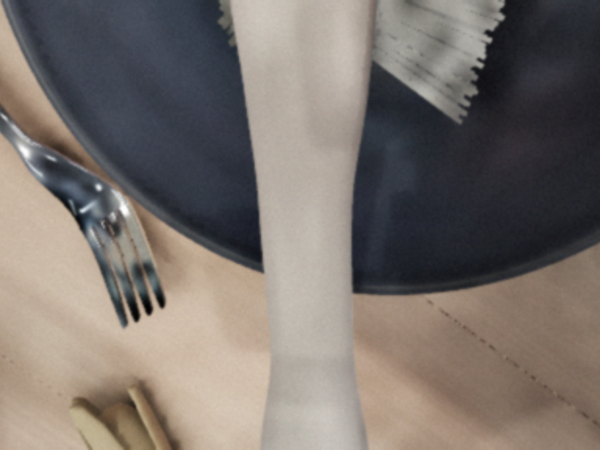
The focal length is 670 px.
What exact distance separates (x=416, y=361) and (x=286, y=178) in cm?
12.7

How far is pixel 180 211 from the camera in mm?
149

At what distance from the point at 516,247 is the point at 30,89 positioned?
0.532 ft

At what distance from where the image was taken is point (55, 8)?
0.14 metres

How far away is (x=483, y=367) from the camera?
0.758ft

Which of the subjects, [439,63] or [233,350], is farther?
[233,350]

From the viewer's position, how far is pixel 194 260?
0.775 feet

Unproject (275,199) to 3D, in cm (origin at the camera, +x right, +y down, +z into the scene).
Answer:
(-0.5, -0.5, 13.2)

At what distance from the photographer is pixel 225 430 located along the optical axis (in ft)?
0.91

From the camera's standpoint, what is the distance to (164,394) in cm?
27.5

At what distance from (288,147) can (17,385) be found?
0.732 feet

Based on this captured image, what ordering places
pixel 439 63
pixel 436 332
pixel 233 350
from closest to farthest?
pixel 439 63 < pixel 436 332 < pixel 233 350

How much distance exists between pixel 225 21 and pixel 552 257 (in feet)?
0.30

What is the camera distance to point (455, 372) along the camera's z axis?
0.23 meters

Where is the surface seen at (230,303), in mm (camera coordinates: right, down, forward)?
(-25, 29, 243)

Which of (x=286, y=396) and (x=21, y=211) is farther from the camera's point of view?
(x=21, y=211)

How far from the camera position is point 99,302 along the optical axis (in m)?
0.26
